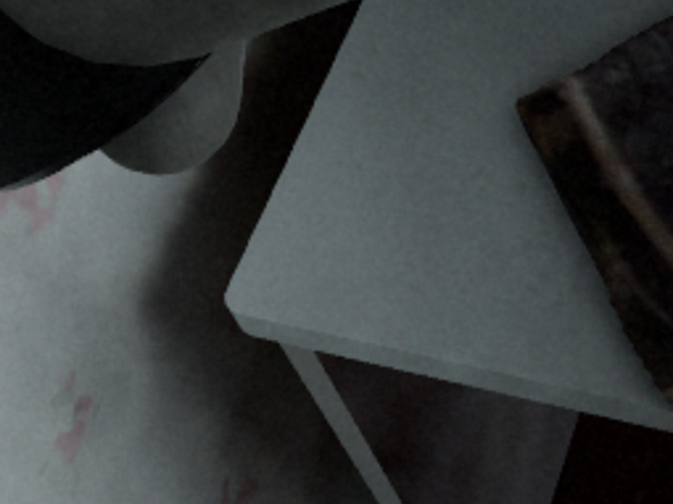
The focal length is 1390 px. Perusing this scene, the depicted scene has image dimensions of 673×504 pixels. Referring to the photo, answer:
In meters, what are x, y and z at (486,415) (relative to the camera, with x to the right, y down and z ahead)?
(0.118, 0.128, 1.080)

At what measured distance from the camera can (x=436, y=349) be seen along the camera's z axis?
2.128 ft

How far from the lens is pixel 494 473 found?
44.90 inches

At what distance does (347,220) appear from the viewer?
698 mm

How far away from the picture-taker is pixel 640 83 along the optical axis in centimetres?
66.3

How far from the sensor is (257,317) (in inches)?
26.84

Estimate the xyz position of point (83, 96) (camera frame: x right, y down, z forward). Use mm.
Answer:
(-46, -28, 259)

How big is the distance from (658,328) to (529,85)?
0.527ft

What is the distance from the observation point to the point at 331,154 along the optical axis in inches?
28.36

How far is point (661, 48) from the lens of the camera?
671 millimetres

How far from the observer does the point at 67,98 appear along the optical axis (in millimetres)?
259

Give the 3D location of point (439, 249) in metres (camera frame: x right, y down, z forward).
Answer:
(0.050, -0.001, 0.676)

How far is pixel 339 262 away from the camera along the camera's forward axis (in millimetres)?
686
